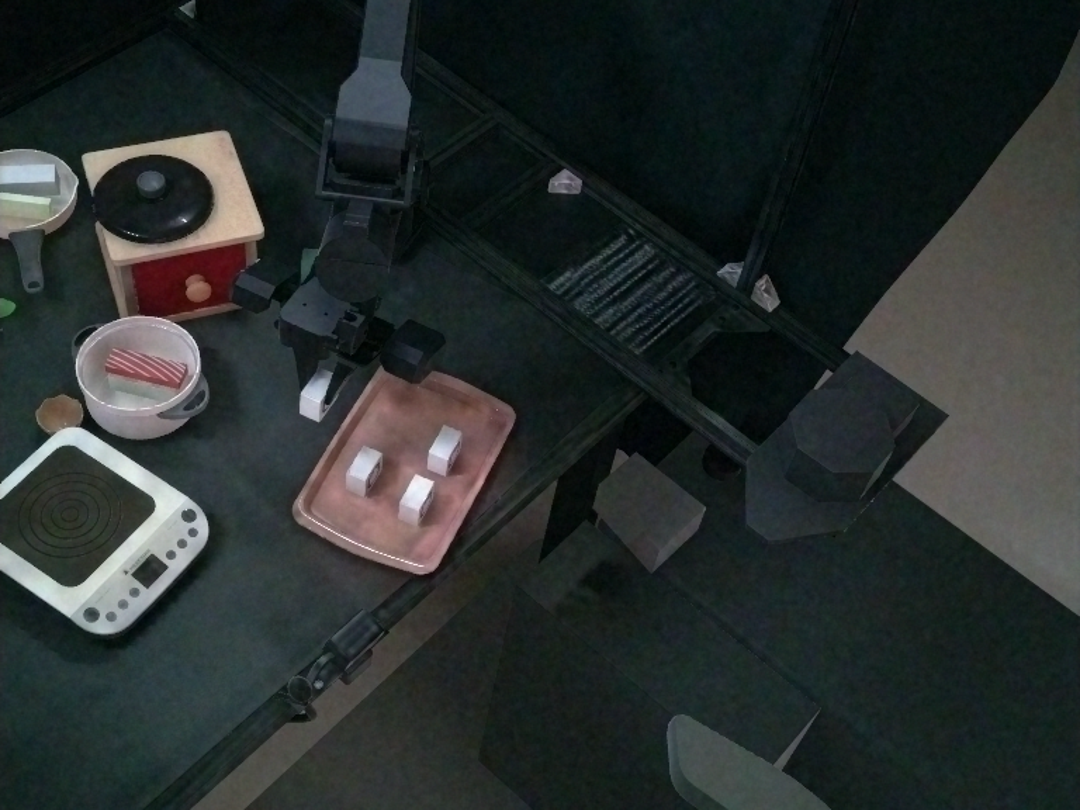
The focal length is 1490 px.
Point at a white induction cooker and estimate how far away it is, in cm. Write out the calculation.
Pixel: (83, 546)
Opposite edges: (8, 475), (169, 589)
Apparent size = sqrt((169 - 8)^2 + (589 - 475)^2) = 197 px
True size ≈ 18.5 cm
Distance = focal length * true size / apparent size = 1490 * 18.5 / 197 = 139.9 cm
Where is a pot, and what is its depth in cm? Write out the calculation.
Pixel: (165, 419)
Opposite edges: (81, 391), (201, 362)
Apparent size = sqrt((201 - 81)^2 + (391 - 362)^2) = 123 px
True size ≈ 11.3 cm
Distance = focal length * true size / apparent size = 1490 * 11.3 / 123 = 136.9 cm
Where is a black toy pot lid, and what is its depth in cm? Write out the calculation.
Pixel: (155, 182)
Opposite edges: (91, 199), (215, 199)
Apparent size = 215 - 91 = 124 px
True size ≈ 11.7 cm
Distance = focal length * true size / apparent size = 1490 * 11.7 / 124 = 140.6 cm
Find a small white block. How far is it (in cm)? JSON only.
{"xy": [310, 408], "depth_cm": 133.4}
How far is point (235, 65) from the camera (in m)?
1.72
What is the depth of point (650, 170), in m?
1.71
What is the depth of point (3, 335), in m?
1.48
